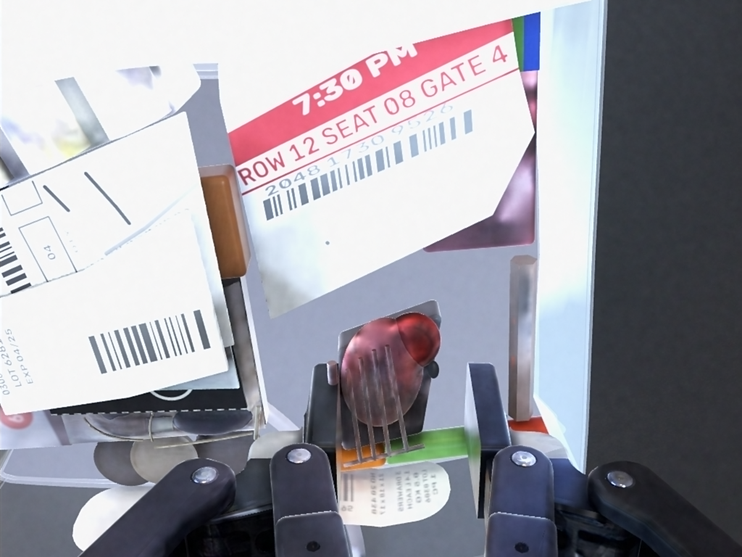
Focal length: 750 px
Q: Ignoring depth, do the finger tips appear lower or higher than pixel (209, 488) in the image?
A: Higher.
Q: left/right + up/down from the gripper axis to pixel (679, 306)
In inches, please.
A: Right 4.9 inches, down 1.3 inches.
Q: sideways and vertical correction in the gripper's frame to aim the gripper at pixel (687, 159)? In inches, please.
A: Right 4.6 inches, up 1.3 inches.
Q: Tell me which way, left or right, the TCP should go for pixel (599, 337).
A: Right.
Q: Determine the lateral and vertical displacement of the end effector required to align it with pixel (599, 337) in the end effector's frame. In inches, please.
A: Right 3.6 inches, down 1.9 inches.
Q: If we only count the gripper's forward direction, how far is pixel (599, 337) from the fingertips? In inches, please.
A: 4.7 inches.
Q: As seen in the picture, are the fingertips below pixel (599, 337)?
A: Yes.
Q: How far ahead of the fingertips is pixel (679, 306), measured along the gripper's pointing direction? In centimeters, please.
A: 12.0 centimeters.
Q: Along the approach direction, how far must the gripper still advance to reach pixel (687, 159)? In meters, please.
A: 0.119 meters.
